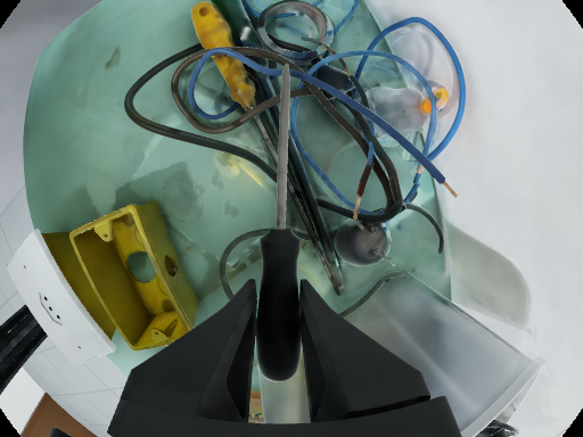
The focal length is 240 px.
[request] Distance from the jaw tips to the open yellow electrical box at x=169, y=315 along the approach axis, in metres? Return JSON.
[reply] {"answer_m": 0.043}
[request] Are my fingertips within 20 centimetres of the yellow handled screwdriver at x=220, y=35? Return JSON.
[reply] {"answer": true}
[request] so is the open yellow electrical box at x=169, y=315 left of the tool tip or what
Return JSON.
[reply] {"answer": true}
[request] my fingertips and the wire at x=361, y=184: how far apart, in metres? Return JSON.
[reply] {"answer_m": 0.079}
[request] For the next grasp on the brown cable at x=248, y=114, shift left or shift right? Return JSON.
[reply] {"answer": "left"}
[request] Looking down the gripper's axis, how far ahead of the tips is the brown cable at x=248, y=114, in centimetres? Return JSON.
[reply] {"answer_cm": 8.1}
